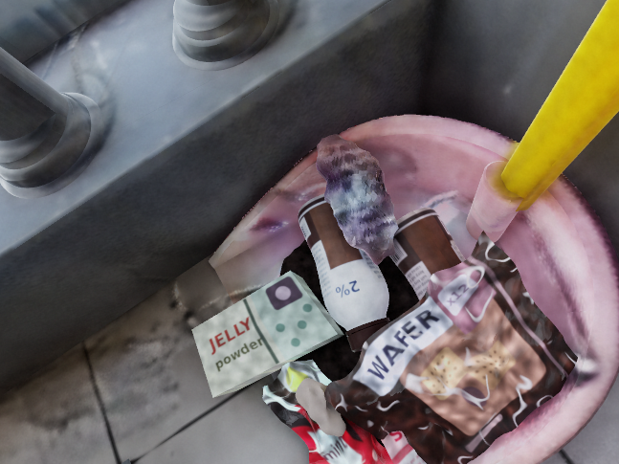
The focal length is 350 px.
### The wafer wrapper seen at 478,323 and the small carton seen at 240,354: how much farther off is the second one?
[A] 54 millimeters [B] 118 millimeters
[A]

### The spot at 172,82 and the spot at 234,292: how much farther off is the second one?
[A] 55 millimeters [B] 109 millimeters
[B]

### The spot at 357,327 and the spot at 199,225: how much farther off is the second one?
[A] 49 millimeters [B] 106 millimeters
[A]

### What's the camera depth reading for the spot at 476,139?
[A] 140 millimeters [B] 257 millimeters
[B]

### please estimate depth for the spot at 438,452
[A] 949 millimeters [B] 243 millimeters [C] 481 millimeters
[B]

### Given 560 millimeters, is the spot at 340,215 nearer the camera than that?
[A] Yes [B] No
[A]

